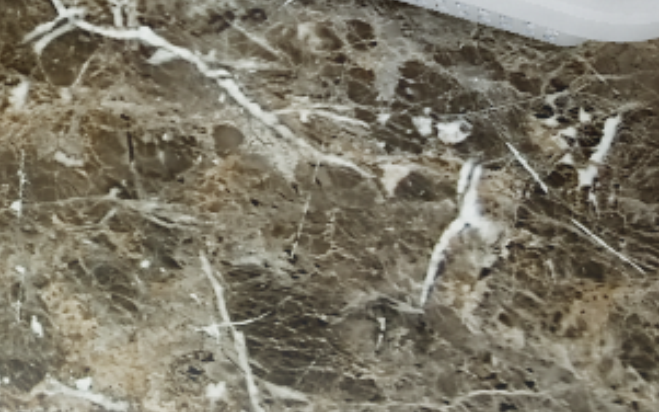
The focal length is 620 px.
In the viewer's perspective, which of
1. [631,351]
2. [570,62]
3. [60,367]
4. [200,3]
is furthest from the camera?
[200,3]

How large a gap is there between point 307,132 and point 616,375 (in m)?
0.181

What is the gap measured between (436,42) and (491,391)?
6.62 inches

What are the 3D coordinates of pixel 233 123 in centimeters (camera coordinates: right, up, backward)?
(-4.7, 4.1, -31.6)

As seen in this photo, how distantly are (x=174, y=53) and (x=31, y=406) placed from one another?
17.8 centimetres

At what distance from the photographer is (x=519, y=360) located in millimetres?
268

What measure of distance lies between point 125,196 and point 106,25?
94mm

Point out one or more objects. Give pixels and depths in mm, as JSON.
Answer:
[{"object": "light grey plastic basket", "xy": [544, 16], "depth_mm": 190}]

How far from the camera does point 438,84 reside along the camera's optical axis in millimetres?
299

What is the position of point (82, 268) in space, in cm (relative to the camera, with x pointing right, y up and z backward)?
(-11.6, -2.9, -31.6)

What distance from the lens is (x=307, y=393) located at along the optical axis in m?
0.284

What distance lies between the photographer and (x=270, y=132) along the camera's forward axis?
31.1cm

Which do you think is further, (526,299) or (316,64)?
(316,64)

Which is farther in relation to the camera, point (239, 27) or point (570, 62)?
point (239, 27)

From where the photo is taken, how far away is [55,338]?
0.312 meters

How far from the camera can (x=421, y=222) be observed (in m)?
0.288

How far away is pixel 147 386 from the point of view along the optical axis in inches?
11.78

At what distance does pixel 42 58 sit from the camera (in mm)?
343
